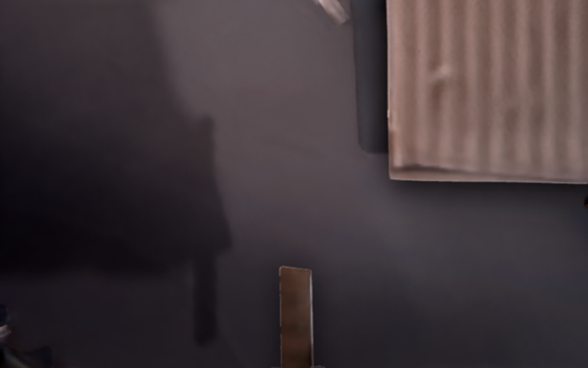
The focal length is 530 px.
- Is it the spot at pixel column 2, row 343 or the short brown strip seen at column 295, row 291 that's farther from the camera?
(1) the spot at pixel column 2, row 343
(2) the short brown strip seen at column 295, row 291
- (1)
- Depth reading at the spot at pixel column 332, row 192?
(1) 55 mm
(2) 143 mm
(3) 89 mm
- (2)
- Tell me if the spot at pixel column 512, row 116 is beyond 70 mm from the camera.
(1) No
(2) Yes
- (2)
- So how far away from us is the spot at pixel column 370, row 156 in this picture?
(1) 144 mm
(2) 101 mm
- (1)
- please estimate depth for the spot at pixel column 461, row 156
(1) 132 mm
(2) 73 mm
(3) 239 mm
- (1)
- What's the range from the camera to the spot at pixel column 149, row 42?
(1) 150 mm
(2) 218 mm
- (1)
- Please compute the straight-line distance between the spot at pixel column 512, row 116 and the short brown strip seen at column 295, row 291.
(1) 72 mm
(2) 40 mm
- (1)
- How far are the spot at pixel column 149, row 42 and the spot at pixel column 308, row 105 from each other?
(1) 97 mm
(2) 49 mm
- (2)
